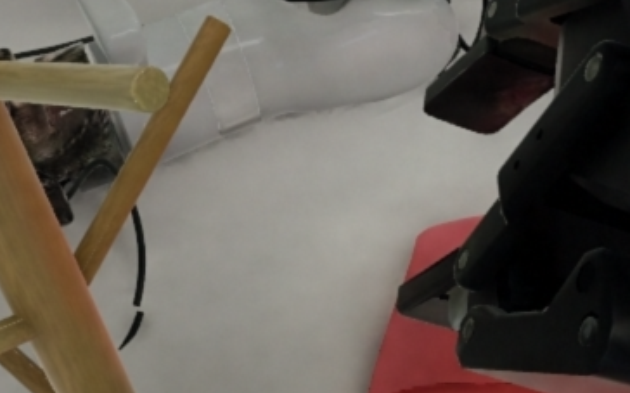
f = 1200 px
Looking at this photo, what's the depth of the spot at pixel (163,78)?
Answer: 22.7 cm.
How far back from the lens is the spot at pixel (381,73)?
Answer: 69.3 cm.
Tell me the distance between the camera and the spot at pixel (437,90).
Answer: 31.7 cm.
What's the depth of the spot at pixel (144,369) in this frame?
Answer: 60.6 cm.
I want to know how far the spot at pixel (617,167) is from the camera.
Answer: 21.7 cm.
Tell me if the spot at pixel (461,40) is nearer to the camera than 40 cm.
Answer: No.
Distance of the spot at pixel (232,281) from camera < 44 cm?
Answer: No.
